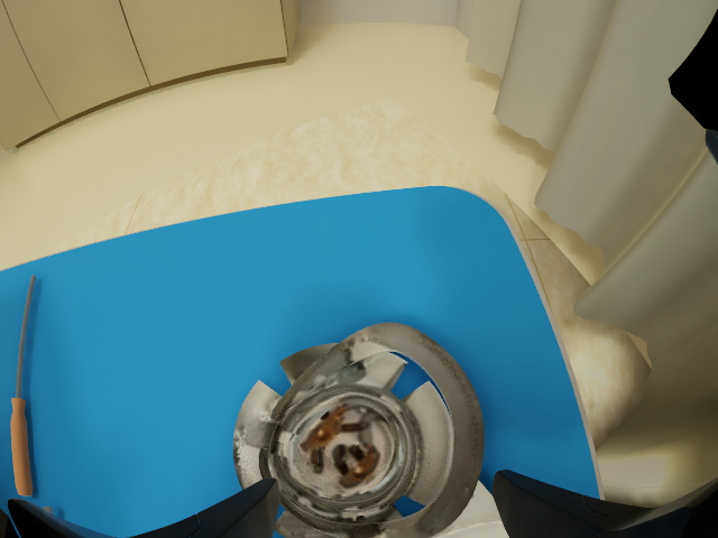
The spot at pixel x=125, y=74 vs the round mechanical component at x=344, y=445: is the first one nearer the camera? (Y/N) N
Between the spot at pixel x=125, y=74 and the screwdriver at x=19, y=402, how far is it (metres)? Approximately 1.238m.
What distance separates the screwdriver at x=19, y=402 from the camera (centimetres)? That's 11.5cm.
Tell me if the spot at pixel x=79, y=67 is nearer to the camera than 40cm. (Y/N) N
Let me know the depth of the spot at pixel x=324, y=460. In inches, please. 4.6in or so.
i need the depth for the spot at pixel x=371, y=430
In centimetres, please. Maybe 12.2cm.
